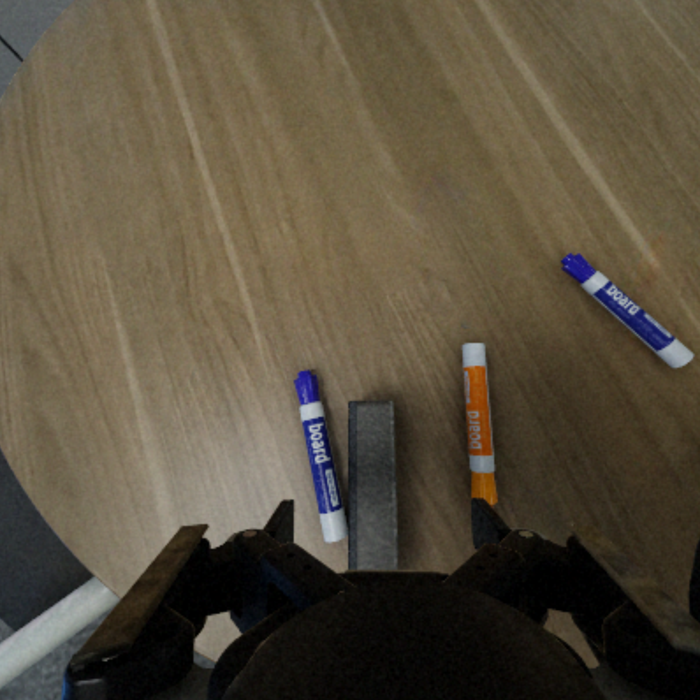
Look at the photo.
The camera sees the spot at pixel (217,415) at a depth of 29.2 cm.
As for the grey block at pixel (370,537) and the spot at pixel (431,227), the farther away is the spot at pixel (431,227).
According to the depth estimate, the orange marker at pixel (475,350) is 27.1 cm from the camera.
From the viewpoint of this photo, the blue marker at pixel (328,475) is 26.2 cm away.
